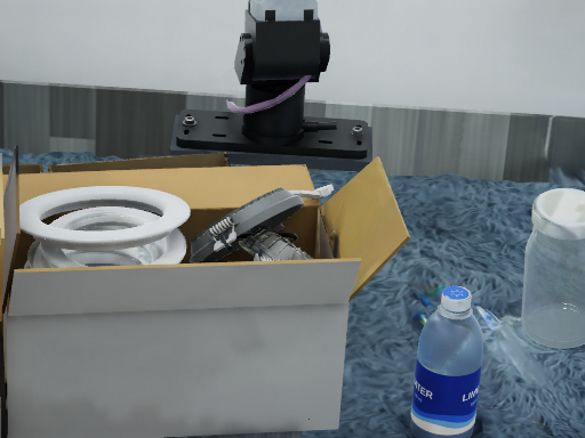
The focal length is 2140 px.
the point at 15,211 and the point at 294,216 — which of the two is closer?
the point at 15,211

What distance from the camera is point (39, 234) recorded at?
1.741 meters

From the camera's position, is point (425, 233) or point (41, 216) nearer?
point (41, 216)

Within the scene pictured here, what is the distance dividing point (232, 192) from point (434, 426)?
1.427 feet

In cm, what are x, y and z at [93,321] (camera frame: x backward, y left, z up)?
(-172.3, 16.1, -8.2)

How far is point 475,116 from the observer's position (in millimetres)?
2682

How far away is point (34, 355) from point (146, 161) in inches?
11.85

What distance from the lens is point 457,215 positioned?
2.626 metres

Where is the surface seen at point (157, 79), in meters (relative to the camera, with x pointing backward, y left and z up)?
(-2.678, 0.170, 0.175)

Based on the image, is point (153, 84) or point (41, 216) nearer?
point (41, 216)

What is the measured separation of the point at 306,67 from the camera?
7.070 ft

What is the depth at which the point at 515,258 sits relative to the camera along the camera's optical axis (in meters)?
2.548

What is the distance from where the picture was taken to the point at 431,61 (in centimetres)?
265.4

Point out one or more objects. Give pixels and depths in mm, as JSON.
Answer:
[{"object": "drink bottle", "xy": [443, 388], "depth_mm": 2174}, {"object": "white trim ring", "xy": [161, 205], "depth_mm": 1814}]

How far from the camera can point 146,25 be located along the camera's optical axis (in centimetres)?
264.2

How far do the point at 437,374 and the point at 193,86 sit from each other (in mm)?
664

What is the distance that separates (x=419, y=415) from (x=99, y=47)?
2.357ft

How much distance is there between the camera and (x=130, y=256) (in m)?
1.825
